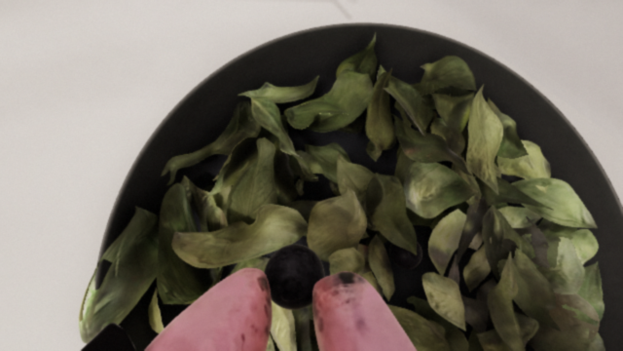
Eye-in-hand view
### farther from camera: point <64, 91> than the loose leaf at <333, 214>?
yes

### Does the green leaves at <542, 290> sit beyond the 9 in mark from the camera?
no

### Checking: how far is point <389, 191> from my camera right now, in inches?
I'd say 4.6 in.

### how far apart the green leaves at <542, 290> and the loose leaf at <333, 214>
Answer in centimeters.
It comes to 11.7 cm.

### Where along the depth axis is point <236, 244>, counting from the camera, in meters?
Estimated at 0.107 m.

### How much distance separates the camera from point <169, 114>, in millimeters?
I'd say 97 mm.

